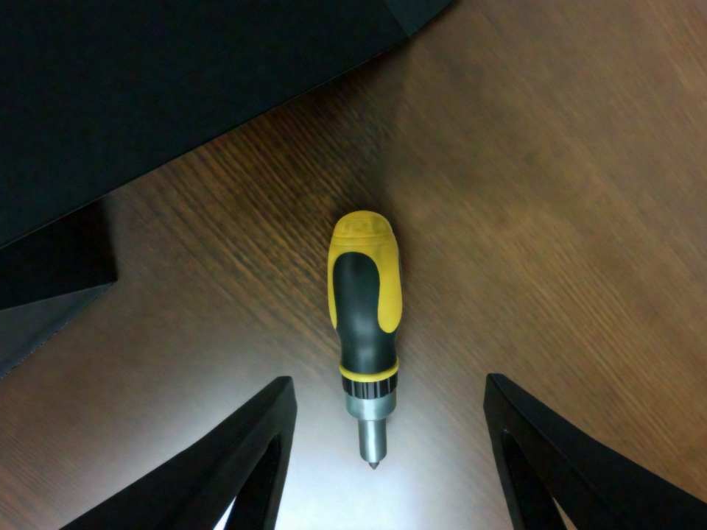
**Question:** Depth of pixel (286, 270) from the viewer?
**Answer:** Approximately 14 cm.

**Question:** Which is nearest the camera out of pixel (287, 393) and pixel (652, 17)?
**Answer:** Pixel (287, 393).

**Question:** Which one is more in the foreground, pixel (353, 335) or pixel (114, 112)?
**Answer:** Pixel (114, 112).

**Question:** Is pixel (473, 468) more than 7 cm from where the picture was taken? (Y/N)
**Answer:** Y.

**Question:** Depth reading at pixel (529, 171)?
**Answer:** Approximately 14 cm.

**Question:** What distance separates pixel (529, 171) from pixel (353, 335)?
**Answer:** Approximately 11 cm.

